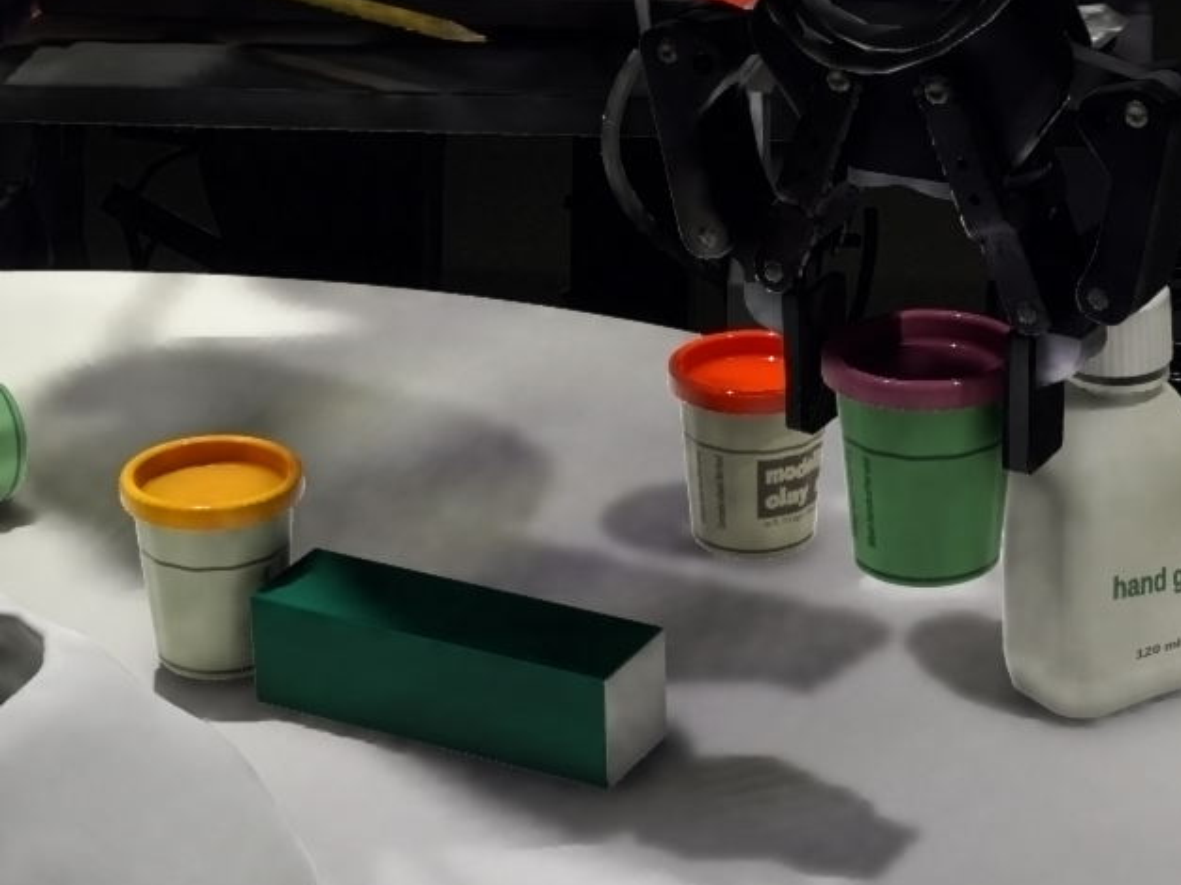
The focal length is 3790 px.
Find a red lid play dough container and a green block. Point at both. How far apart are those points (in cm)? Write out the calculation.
Red lid play dough container: at (744, 501), depth ≈ 111.4 cm
Green block: at (430, 688), depth ≈ 101.6 cm
Gap across the image ≈ 9.5 cm
Depth gap = 111.4 − 101.6 = 9.8 cm
Total distance = √(gap across the image² + depth gap²) = √(9.5² + 9.8²) = 13.6 cm
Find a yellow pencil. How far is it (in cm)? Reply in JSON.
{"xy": [390, 16], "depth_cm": 133.7}
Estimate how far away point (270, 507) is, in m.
1.038
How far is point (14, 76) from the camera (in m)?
1.368
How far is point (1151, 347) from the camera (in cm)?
100.4
